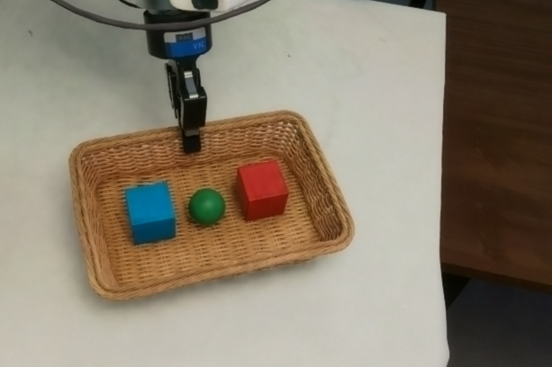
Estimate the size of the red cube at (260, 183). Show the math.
Actual size ≈ 6.8 cm
Endpoints: (256, 163), (267, 217)
Apparent size = √((267 − 256)² + (217 − 163)²) = 55 px
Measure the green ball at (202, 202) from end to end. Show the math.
Actual size ≈ 4.4 cm
Endpoints: (193, 193), (220, 220)
Apparent size = √((220 − 193)² + (220 − 193)²) = 38 px
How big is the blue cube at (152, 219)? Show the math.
Actual size ≈ 6.8 cm
Endpoints: (146, 185), (156, 241)
Apparent size = √((156 − 146)² + (241 − 185)²) = 57 px
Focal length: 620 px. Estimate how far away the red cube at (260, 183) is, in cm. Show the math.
Depth = focal length × actual size ÷ apparent size = 620 × 6.8 ÷ 55 = 76.7 cm
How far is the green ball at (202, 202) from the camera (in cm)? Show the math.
Depth = focal length × actual size ÷ apparent size = 620 × 4.4 ÷ 38 = 71.8 cm
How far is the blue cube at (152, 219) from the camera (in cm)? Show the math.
Depth = focal length × actual size ÷ apparent size = 620 × 6.8 ÷ 57 = 74.0 cm
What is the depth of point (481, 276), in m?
0.809
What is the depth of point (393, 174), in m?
0.844
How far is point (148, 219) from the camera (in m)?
0.695
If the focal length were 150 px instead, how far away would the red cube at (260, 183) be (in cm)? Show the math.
Depth = focal length × actual size ÷ apparent size = 150 × 6.8 ÷ 55 = 18.5 cm
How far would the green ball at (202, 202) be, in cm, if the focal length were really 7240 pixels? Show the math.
Depth = focal length × actual size ÷ apparent size = 7240 × 4.4 ÷ 38 = 838.3 cm
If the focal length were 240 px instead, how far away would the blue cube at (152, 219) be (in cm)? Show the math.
Depth = focal length × actual size ÷ apparent size = 240 × 6.8 ÷ 57 = 28.6 cm
